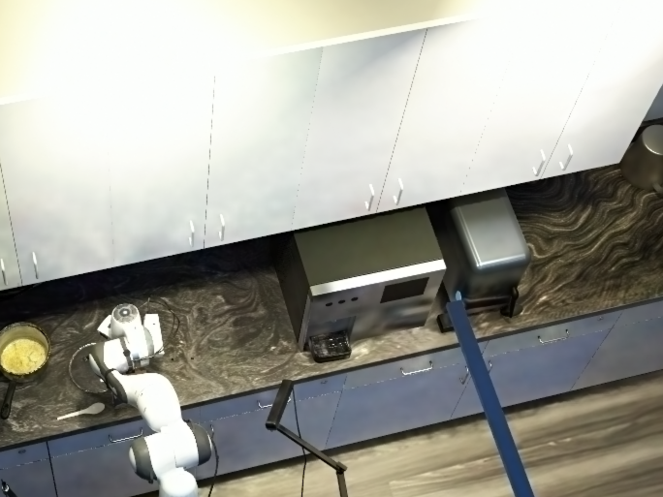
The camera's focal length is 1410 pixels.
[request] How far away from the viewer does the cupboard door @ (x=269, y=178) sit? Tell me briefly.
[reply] I'd estimate 3.86 metres.
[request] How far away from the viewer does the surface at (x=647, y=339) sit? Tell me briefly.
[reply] I'd estimate 5.11 metres.
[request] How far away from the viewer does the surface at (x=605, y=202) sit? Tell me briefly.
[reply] I'd estimate 4.88 metres.
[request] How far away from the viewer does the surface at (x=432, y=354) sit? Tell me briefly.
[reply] I'd estimate 4.62 metres.
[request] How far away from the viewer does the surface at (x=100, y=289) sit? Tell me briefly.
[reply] I'd estimate 4.52 metres.
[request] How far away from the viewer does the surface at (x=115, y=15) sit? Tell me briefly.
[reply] I'd estimate 3.35 metres.
